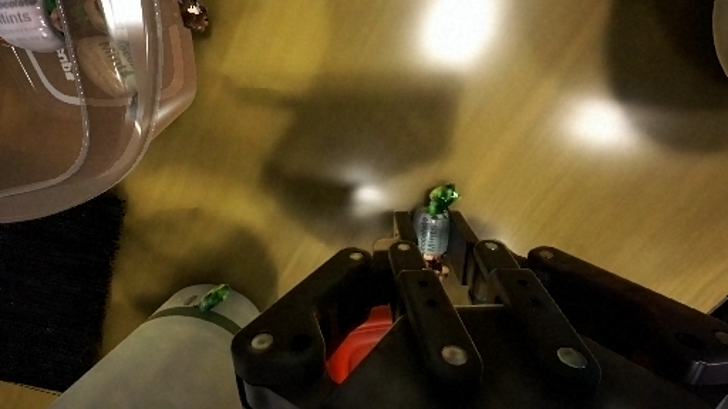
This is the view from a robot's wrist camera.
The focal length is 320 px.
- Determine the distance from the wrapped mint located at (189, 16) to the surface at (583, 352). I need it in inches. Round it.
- Roughly 7 in
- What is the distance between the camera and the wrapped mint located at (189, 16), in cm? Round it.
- Roughly 13 cm
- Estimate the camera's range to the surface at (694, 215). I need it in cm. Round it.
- Roughly 17 cm
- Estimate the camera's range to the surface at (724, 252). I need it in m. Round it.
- Roughly 0.18 m
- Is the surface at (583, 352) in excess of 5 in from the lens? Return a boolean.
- False
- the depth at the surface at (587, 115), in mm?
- Roughly 154 mm
